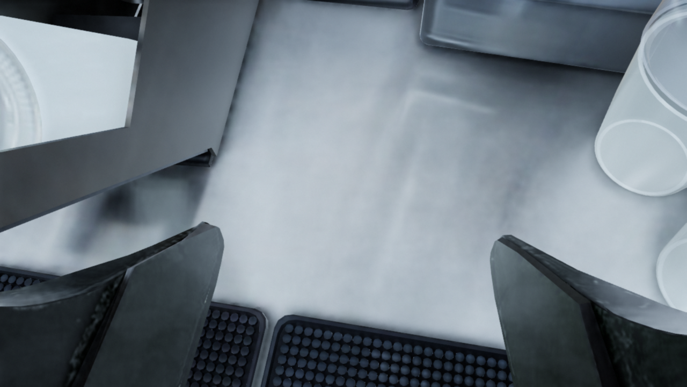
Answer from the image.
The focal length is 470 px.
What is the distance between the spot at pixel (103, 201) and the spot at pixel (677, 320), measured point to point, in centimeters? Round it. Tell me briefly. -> It comes to 37 centimeters.
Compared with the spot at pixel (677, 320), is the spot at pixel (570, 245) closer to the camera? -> no
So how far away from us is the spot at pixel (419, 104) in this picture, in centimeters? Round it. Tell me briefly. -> Roughly 38 centimeters.
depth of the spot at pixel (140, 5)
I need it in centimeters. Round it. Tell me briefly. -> About 45 centimeters.
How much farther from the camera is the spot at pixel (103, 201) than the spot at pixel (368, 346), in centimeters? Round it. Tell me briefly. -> Looks like 7 centimeters.
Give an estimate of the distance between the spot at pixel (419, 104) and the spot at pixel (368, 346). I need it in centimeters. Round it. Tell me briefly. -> ~19 centimeters
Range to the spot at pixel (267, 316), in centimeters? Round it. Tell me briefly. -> Around 31 centimeters.
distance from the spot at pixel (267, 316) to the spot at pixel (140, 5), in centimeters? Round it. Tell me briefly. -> About 33 centimeters apart.
